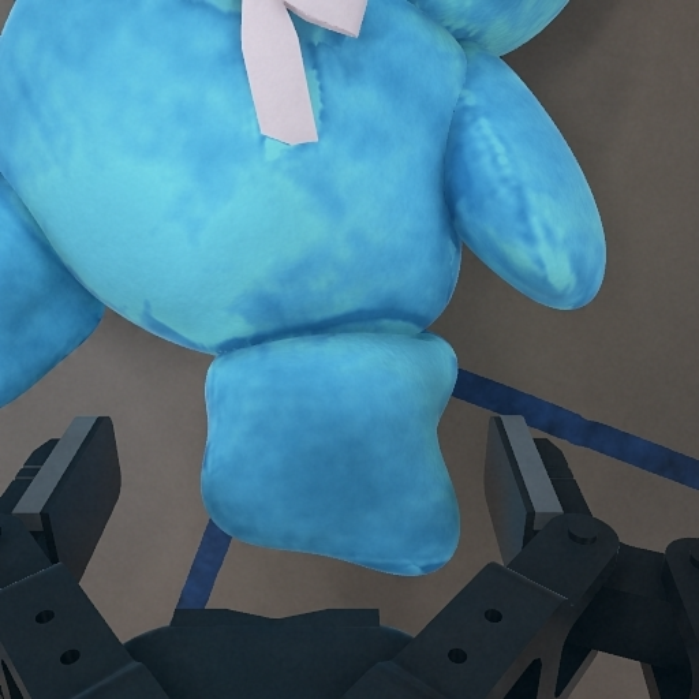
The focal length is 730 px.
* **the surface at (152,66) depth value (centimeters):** 13
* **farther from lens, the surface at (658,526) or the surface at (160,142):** surface at (658,526)
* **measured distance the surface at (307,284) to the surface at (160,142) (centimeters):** 4
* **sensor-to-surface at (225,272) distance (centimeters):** 14
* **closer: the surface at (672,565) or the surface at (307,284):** surface at (672,565)
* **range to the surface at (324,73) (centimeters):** 13
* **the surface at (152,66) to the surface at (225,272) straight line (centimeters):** 4
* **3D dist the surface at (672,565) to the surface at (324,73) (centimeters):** 10
